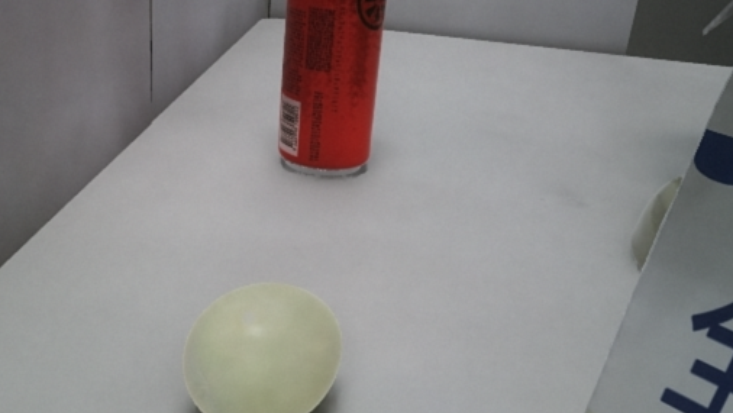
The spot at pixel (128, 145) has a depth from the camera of 49.9 cm.
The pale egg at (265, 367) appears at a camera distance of 24.0 cm.
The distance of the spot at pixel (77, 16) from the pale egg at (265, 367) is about 24.5 cm.
